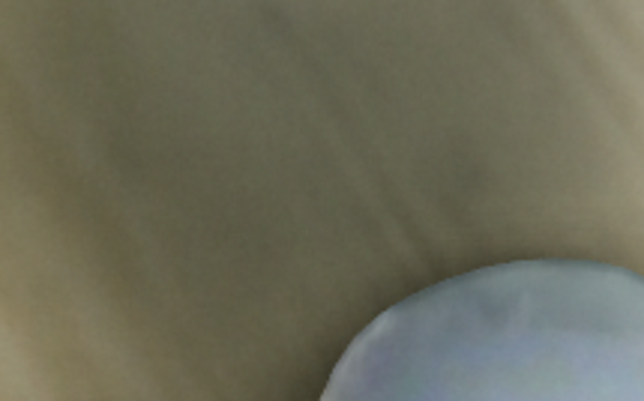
[request] What's the distance from my viewpoint to pixel (280, 25)? In mm, please.
[reply] 97 mm.
[request] What depth does the camera see pixel (241, 136) at? In mm, please.
[reply] 99 mm.
[request] Need depth of pixel (624, 366) from the camera. In mm, please.
[reply] 93 mm.
